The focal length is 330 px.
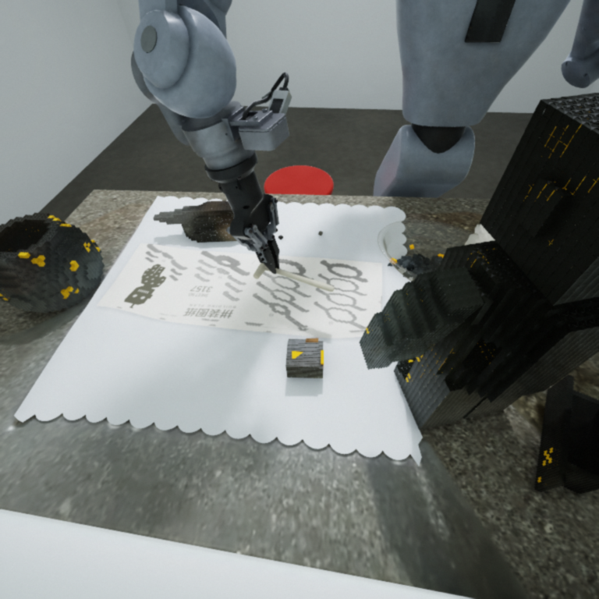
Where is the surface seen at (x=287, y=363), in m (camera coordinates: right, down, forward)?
(-0.018, 0.095, 0.485)

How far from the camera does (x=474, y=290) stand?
0.26m

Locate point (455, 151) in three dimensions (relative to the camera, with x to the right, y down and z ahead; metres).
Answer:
(0.364, -0.345, 0.766)

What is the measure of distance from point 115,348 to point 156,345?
2.70 inches

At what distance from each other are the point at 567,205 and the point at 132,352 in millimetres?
581

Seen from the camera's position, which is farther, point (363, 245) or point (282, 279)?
point (363, 245)

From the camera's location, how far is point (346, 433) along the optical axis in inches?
17.95

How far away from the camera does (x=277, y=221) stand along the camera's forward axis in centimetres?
50.7

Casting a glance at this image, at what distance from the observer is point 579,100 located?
0.20m

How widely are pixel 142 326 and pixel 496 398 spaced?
0.54m

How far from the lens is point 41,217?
1.944 ft

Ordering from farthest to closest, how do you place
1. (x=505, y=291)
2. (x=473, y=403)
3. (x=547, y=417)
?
(x=547, y=417) → (x=473, y=403) → (x=505, y=291)

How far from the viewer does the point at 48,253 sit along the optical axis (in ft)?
1.81

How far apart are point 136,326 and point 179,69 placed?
41.9cm

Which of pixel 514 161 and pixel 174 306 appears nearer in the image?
pixel 514 161

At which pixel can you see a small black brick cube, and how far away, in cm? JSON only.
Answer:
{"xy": [316, 353], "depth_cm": 49.4}

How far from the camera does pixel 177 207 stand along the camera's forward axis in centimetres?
80.5

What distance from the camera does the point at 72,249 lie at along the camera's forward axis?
58.4 centimetres
